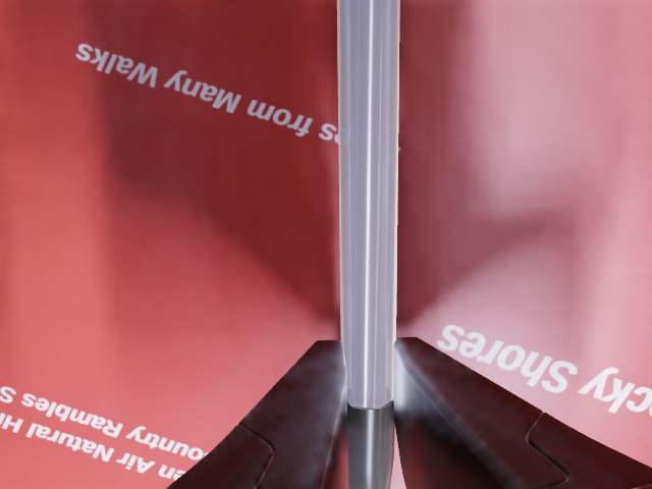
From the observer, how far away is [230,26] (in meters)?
0.11

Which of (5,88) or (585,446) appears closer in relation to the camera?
(585,446)

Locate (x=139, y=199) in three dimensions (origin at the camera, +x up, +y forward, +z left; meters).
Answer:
(0.008, 0.118, 0.032)

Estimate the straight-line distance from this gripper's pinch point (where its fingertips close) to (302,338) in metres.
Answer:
0.01

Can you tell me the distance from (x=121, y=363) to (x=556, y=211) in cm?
8.1

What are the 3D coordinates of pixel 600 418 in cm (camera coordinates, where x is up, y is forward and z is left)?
(-3.1, 12.3, -4.9)

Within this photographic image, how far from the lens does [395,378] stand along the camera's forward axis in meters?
0.10

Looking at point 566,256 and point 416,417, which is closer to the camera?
point 416,417

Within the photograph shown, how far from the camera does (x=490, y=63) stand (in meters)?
0.11

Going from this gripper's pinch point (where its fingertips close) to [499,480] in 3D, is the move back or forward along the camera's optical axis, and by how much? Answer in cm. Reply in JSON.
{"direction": "back", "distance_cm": 4.8}

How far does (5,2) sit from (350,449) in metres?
0.09

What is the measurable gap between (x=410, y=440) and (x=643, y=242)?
0.05 meters

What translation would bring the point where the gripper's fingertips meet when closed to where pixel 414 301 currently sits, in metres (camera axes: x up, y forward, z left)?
(0.011, 0.008, -0.010)

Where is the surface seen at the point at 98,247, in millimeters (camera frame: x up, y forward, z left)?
(0, 121, 40)

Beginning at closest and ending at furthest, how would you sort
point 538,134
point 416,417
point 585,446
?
point 585,446 < point 416,417 < point 538,134

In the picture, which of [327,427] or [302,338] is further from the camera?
[302,338]

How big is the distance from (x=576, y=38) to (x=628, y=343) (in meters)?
0.05

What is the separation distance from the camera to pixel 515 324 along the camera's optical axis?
0.391 feet

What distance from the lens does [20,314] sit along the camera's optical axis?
12.6cm

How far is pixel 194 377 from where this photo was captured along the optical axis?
127 millimetres

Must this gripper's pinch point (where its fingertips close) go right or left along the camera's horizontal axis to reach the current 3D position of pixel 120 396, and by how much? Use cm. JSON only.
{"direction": "left", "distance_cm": 4.4}

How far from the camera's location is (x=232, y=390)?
127mm

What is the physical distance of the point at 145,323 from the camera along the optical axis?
124 mm

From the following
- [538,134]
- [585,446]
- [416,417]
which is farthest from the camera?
[538,134]

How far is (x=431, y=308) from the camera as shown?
0.392ft
